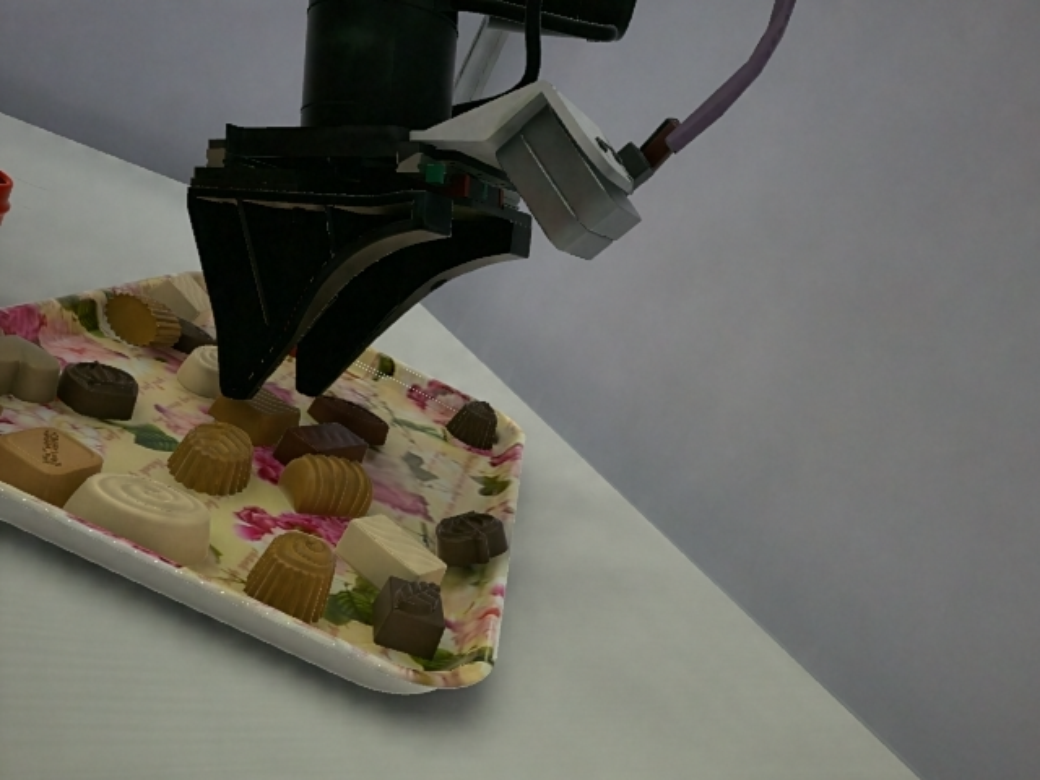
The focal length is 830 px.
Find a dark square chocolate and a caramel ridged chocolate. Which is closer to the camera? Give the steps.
Dark square chocolate: at (394, 623), depth ≈ 25.3 cm
Caramel ridged chocolate: at (298, 481), depth ≈ 30.7 cm
Depths: 25.3 < 30.7
Closer to the camera: dark square chocolate
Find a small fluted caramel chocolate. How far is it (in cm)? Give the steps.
Location: (143, 324)
Opposite edges: (104, 313), (180, 330)
Size in the image = √((180 - 104)² + (330 - 313)²) = 78 px
Real size ≈ 3.4 cm
Depth = focal length × real size / size in the image = 830 × 3.4 / 78 = 36.2 cm
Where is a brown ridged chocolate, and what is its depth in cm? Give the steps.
Location: (212, 454)
Opposite edges: (173, 451), (251, 464)
Size in the image = √((251 - 173)² + (464 - 451)²) = 79 px
Real size ≈ 2.7 cm
Depth = focal length × real size / size in the image = 830 × 2.7 / 79 = 28.4 cm
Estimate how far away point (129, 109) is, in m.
0.773
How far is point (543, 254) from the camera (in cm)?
74.4
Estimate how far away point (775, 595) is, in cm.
48.5
